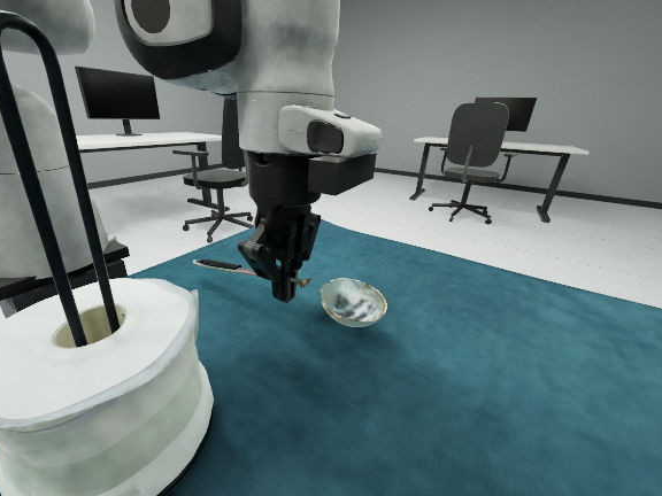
Q1. Tell me the distance from the camera to point (56, 407). A rough figure will do.
A1. around 12 cm

Q2. What distance separates the ladle located at (354, 311) from the black wire paper towel stand located at (51, 248)? A rough figure will do.
A2. around 27 cm

Q3. Next: the black wire paper towel stand located at (51, 248) or the ladle located at (354, 311), which is closer to the camera?
A3. the black wire paper towel stand

Q4. Along the camera's viewing axis, how much farther is point (301, 49) than point (136, 455)? A rough figure will do.
A4. around 6 cm

Q5. Say which is more distant from the camera: point (83, 438) or point (322, 148).
A5. point (322, 148)

Q6. Can you measure point (136, 455) to point (301, 49)? A rough figure will do.
A6. around 29 cm

Q7. What's the depth to point (266, 434)? A rough figure will do.
A7. around 22 cm

Q8. Estimate the camera's range to point (338, 177). A rough figure will do.
A8. around 22 cm

